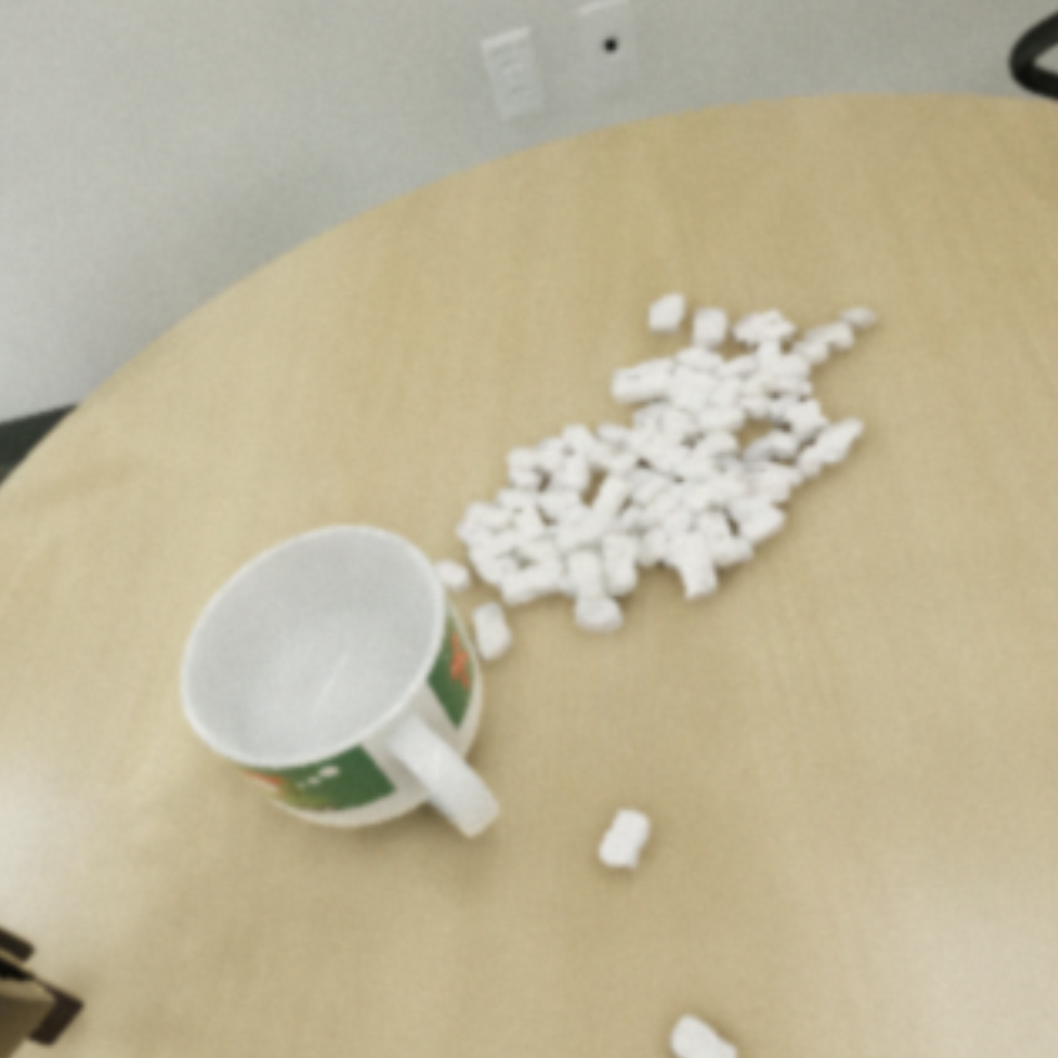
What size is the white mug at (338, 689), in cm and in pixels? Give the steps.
Actual size: about 12.4 cm
Endpoints: (184, 710), (478, 671)
Size in the image = sqrt((478 - 184)^2 + (710 - 671)^2) = 297 px
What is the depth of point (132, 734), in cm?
53.7
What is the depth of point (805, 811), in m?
0.399
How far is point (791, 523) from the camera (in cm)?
48.4
